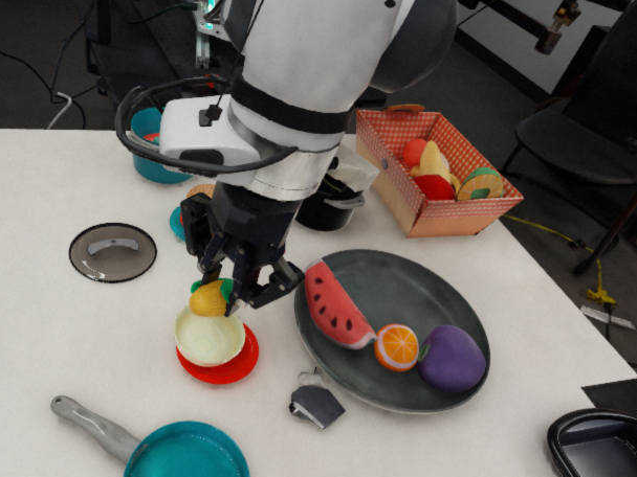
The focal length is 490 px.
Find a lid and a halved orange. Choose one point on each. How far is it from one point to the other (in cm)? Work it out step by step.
Lid: pixel (102, 243), depth ≈ 64.6 cm
Halved orange: pixel (398, 356), depth ≈ 57.1 cm
Difference in the image plane ≈ 38.8 cm
Depth difference = 64.6 − 57.1 = 7.5 cm
Total distance = √(difference in the image plane² + depth difference²) = √(38.8² + 7.5²) = 39.5 cm
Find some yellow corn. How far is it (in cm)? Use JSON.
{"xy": [200, 302], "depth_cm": 47.6}
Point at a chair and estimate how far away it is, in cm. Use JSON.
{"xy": [577, 148], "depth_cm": 193.1}
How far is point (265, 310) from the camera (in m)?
0.64
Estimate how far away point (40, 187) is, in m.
0.73
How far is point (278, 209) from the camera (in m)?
0.38
